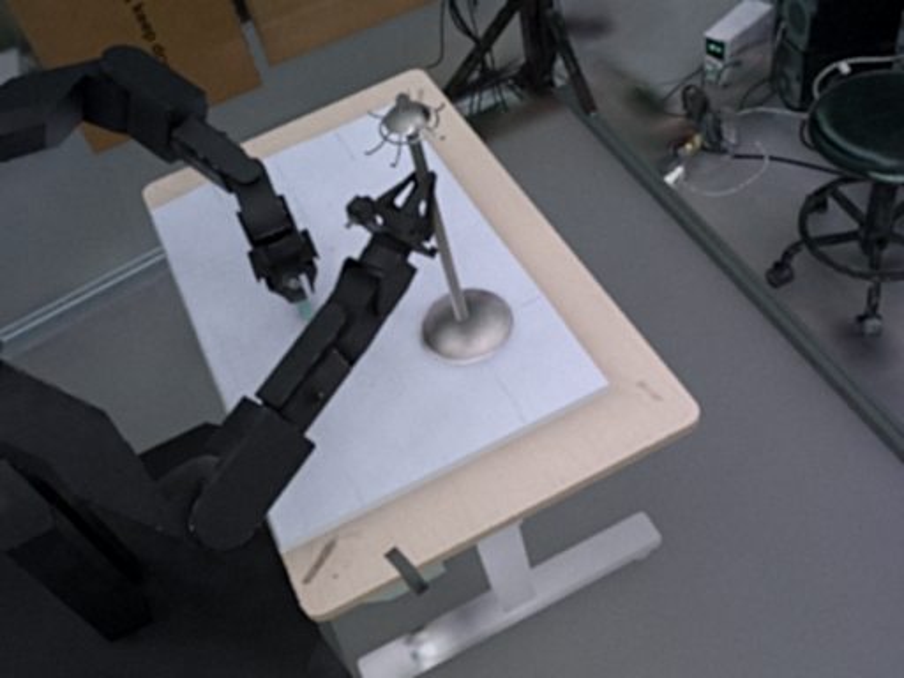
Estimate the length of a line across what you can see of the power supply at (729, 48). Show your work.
Real size ≈ 22.7 cm
Endpoints: (704, 69), (771, 14)
Apparent size = √((771 - 704)² + (69 - 14)²) = 87 px
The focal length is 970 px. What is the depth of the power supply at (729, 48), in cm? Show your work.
Depth = focal length × real size / apparent size = 970 × 22.7 / 87 = 253.1 cm
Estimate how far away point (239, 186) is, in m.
1.40
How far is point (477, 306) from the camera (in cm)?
147.1
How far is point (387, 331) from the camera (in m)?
1.50
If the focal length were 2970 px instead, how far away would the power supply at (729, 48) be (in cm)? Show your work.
Depth = focal length × real size / apparent size = 2970 × 22.7 / 87 = 774.9 cm
